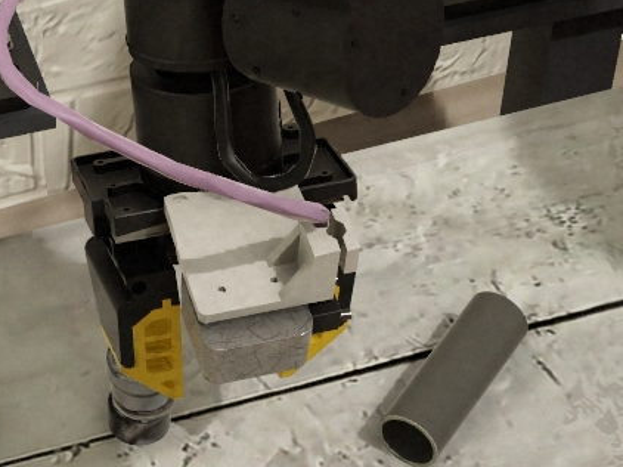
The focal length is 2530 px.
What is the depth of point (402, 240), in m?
1.19
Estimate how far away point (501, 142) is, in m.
1.24
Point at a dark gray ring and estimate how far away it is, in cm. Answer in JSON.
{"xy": [136, 438], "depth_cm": 110.5}
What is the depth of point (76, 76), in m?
1.58
